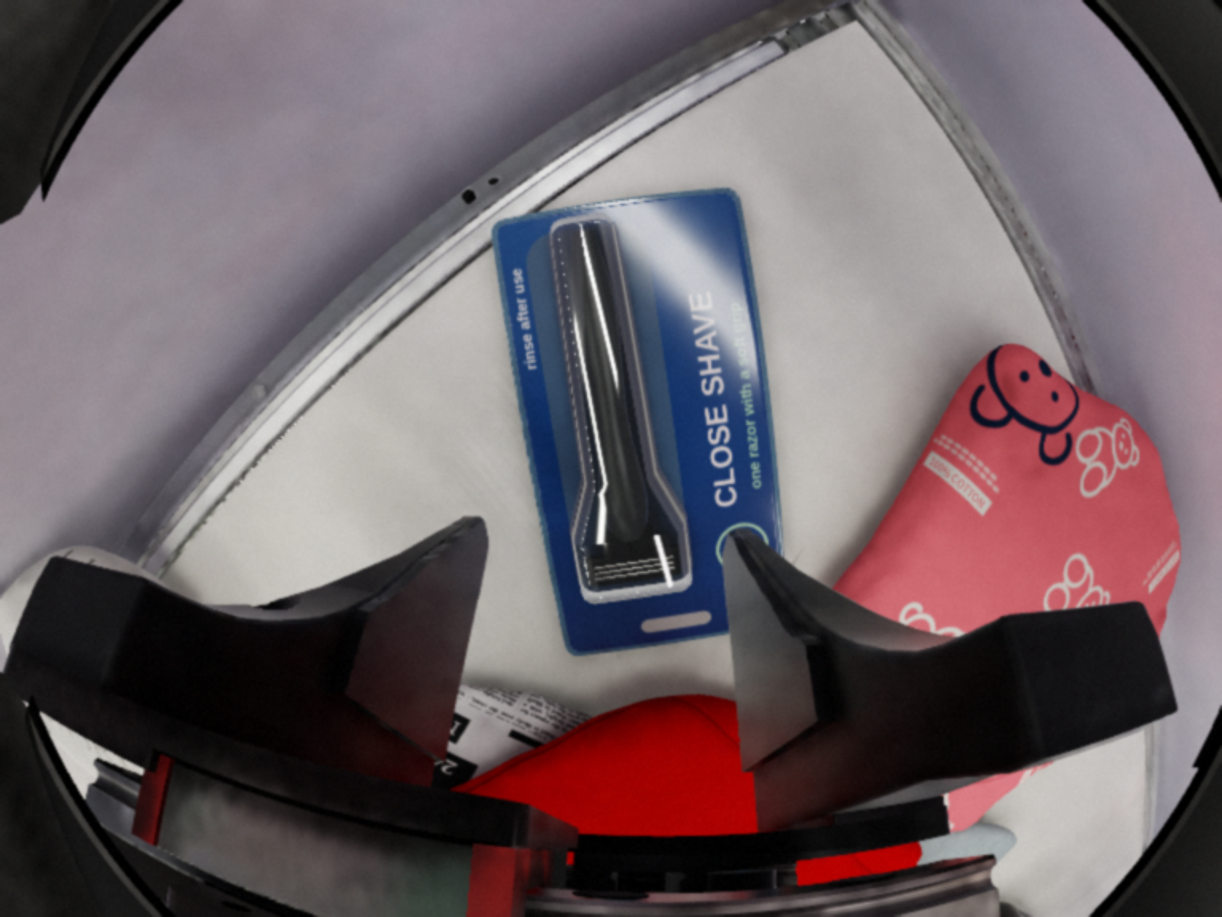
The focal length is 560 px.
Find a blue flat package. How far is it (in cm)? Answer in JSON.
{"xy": [621, 349], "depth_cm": 20.4}
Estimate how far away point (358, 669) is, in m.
0.08
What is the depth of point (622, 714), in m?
0.23
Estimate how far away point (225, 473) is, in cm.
25.6
